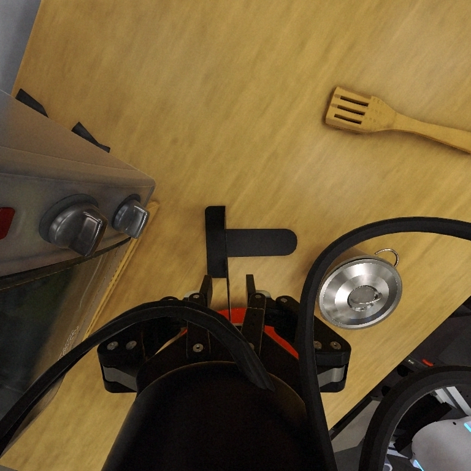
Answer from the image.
width (the silver pot lid at (357, 289)) = 12 centimeters
